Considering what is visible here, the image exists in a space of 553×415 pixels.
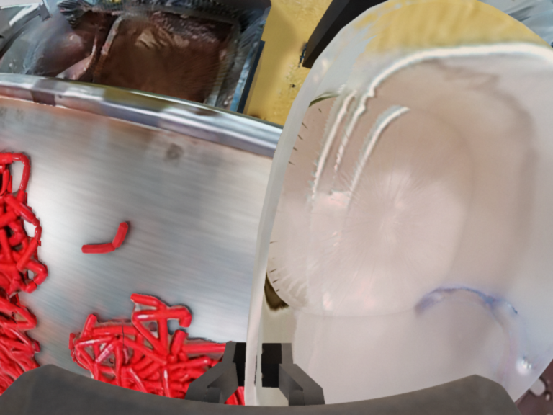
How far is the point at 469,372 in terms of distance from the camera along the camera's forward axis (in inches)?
8.01

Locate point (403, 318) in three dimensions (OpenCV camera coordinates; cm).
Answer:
(16.5, 14.3, 31.1)

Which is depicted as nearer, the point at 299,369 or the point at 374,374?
the point at 299,369

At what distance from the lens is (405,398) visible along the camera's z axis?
7.5 centimetres

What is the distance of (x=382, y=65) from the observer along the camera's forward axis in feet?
0.511

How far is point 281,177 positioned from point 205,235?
0.347 meters

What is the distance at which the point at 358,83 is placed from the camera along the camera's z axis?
0.205 meters

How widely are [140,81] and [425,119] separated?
2.021 feet

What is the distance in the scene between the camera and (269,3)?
507 millimetres

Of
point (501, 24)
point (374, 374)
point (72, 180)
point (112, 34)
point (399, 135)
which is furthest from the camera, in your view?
point (112, 34)

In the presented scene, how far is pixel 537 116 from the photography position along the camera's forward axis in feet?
0.479

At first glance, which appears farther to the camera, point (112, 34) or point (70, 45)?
point (112, 34)

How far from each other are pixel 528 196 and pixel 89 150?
22.85 inches

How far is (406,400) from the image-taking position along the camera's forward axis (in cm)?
7.3

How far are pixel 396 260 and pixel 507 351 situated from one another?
176mm

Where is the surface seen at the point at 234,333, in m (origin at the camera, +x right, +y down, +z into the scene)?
(-0.074, 0.222, 0.448)

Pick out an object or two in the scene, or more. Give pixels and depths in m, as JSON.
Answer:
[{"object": "red sausage string", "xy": [108, 246], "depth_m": 0.379}]

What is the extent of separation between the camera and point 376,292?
12.28 inches
